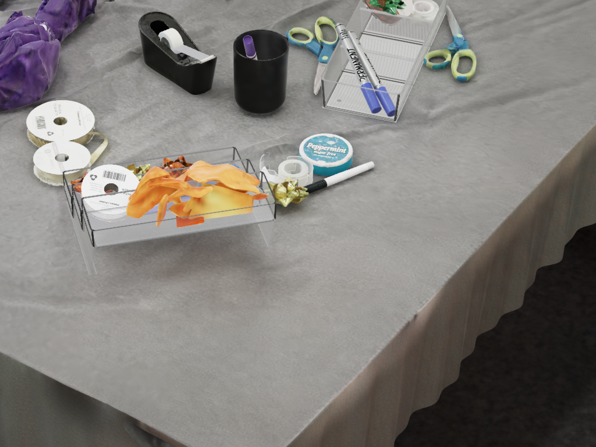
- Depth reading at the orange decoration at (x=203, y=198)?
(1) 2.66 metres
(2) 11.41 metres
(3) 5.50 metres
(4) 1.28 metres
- 1
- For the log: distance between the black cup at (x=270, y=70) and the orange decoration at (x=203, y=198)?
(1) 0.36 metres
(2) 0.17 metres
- 1
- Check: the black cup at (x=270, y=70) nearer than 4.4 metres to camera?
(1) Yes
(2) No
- 1
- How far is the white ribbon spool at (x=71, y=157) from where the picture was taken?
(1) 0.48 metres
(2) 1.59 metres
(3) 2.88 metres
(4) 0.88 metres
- 3
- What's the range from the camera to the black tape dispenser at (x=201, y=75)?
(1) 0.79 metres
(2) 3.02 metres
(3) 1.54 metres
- 2
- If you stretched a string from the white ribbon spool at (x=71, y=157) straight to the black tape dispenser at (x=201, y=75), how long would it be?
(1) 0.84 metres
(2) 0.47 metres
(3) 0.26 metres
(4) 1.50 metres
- 3
